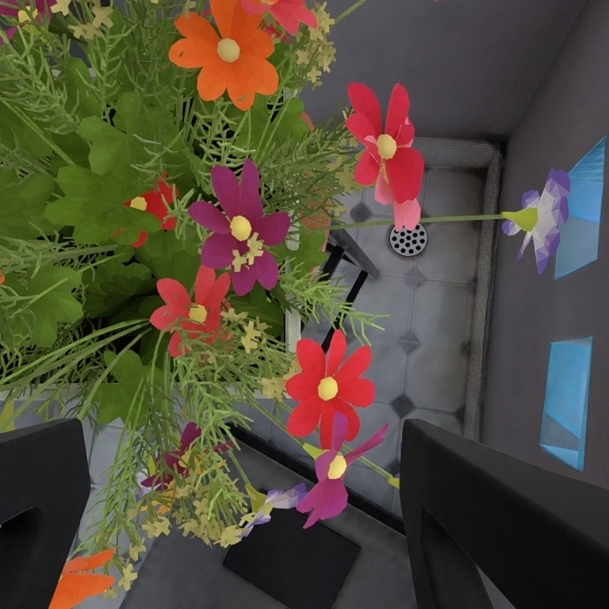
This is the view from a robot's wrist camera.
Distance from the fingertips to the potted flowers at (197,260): 6.2 inches.
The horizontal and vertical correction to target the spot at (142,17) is 1.6 inches left and 3.4 inches up.
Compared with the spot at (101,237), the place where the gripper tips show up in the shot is lower.
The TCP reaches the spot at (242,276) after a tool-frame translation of 0.3 inches left, 0.6 inches up and 2.3 inches forward.
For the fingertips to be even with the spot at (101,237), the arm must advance 4.8 inches.
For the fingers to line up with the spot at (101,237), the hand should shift 2.7 inches left.
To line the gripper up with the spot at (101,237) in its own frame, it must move 0.6 inches up.
